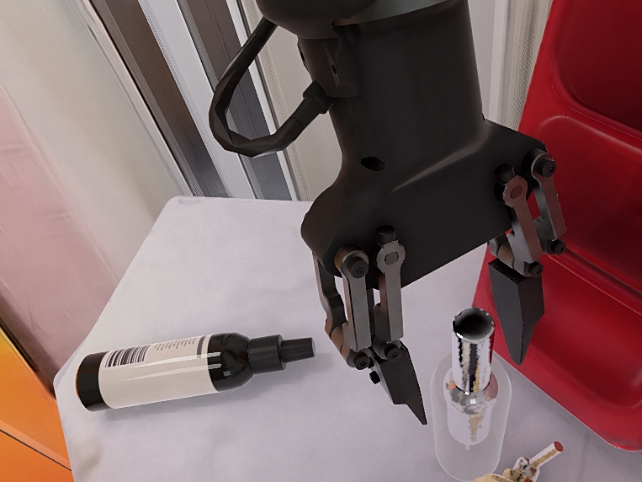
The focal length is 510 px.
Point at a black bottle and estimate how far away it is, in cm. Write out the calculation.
Pixel: (134, 382)
Edges: (75, 385), (248, 358)
Apparent size = √((248 - 75)² + (385 - 358)²) = 175 px
Physical size ≈ 11.5 cm
Depth = focal length × physical size / apparent size = 510 × 11.5 / 175 = 33.5 cm
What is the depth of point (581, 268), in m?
0.264
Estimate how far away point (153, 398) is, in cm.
34.5
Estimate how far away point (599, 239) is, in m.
0.379
